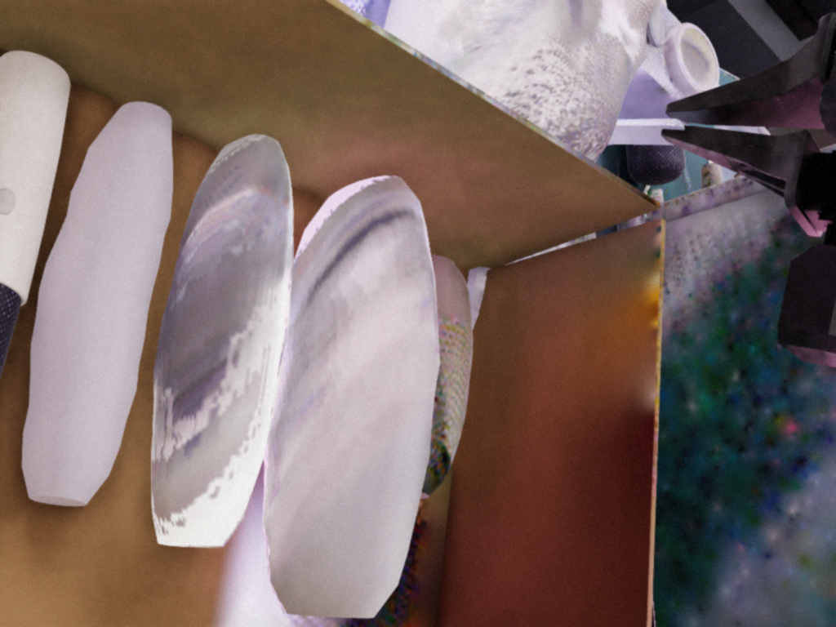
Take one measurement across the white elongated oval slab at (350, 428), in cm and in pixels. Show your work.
Actual size ≈ 15.0 cm
Opposite edges: (322, 616), (389, 175)
Apparent size = √((389 - 322)² + (616 - 175)²) = 446 px
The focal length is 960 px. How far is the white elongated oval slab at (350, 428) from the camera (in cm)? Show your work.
Distance from the camera = focal length · actual size / apparent size = 960 · 15.0 / 446 = 32.3 cm
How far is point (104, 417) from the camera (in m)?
0.286
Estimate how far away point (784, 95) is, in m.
0.394
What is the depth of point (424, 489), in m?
0.370
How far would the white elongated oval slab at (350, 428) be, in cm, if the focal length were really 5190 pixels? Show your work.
Distance from the camera = focal length · actual size / apparent size = 5190 · 15.0 / 446 = 174.6 cm
